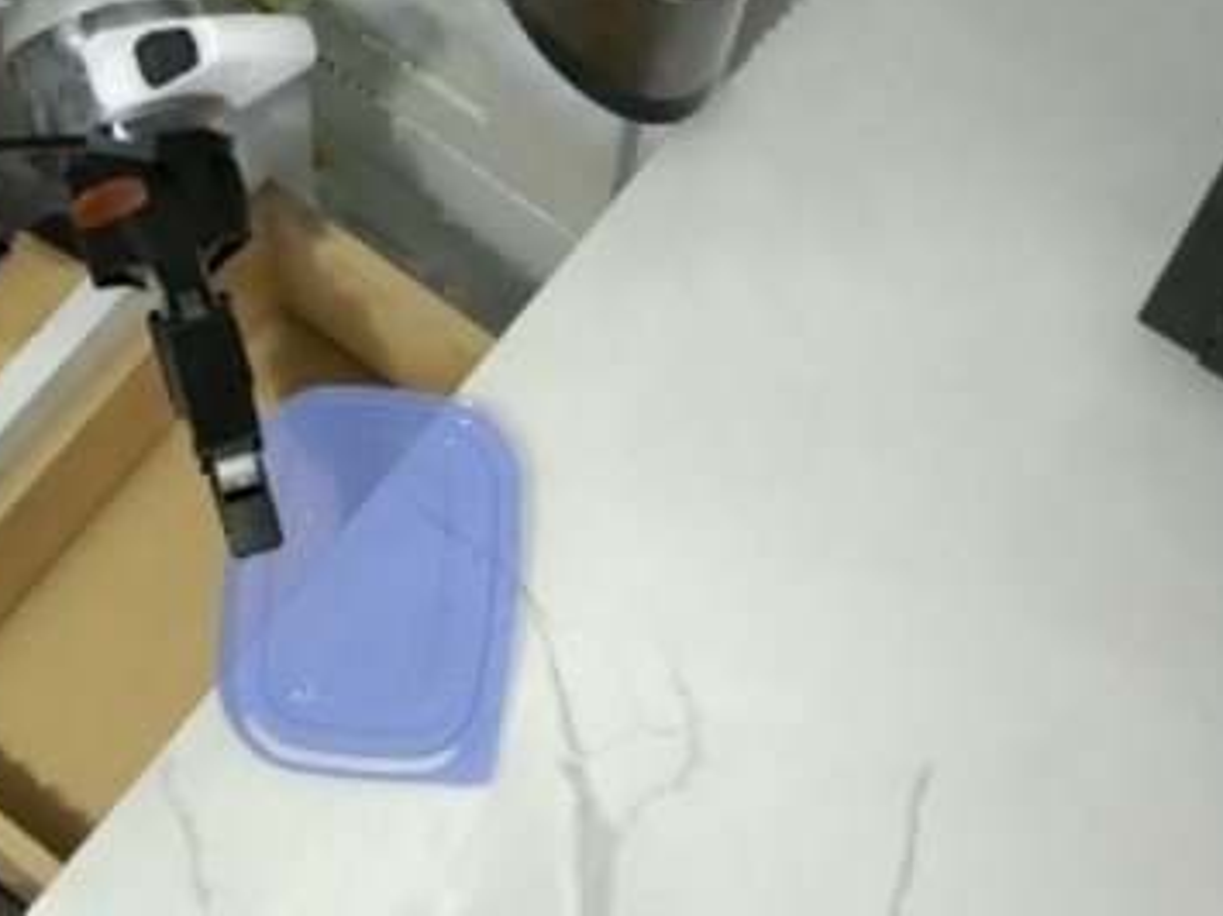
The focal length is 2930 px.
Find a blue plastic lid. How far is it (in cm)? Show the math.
Location: (449, 631)
Opposite edges: (224, 569), (516, 598)
Span in pixels = √((516 - 224)² + (598 - 569)²) = 293 px
True span ≈ 12.0 cm
Distance = focal length × true span / span in pixels = 2930 × 12.0 / 293 = 120.0 cm
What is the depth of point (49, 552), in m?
1.408
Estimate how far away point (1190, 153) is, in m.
1.298
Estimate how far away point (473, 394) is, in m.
1.250
